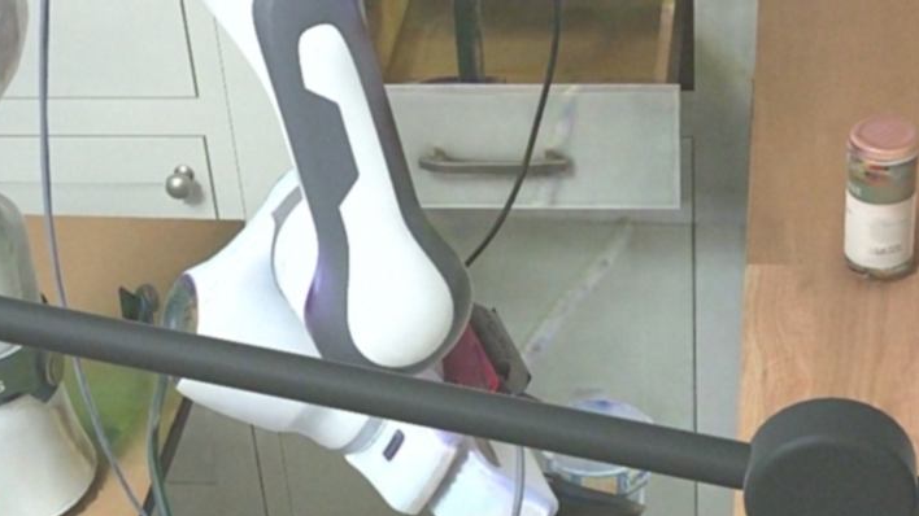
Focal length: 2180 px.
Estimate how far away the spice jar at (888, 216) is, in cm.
147.5
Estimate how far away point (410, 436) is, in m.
1.379
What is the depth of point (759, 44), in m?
1.817
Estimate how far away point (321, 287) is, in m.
1.262
